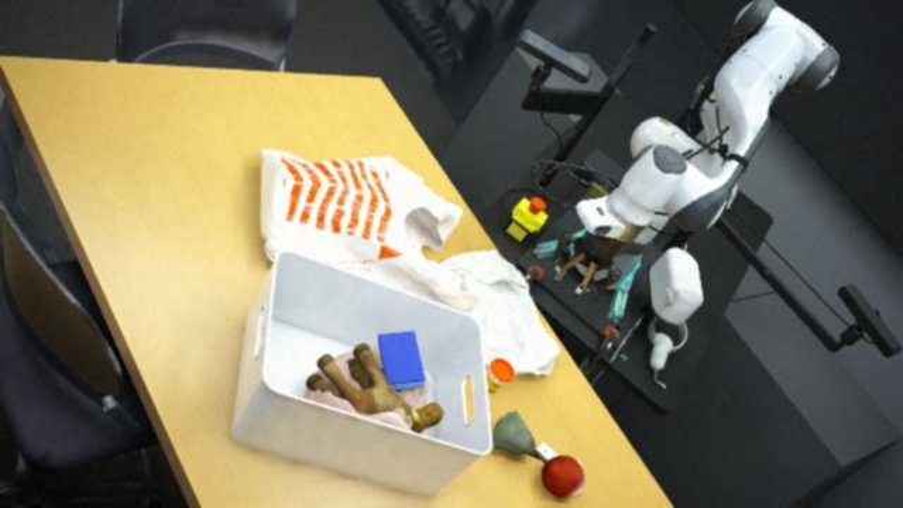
**Question:** Let's figure out how wide the blue sponge is. Tell me briefly.
**Answer:** About 0.06 m.

**Question:** what is distance of the brown plush toy at x=388, y=400 to the camera
Tell me briefly.
**Answer:** Depth: 1.61 m.

**Question:** Which of the stop button at x=528, y=222 and the red plush toy at x=556, y=467 is the camera farther from? Tell me briefly.
**Answer:** I think the stop button.

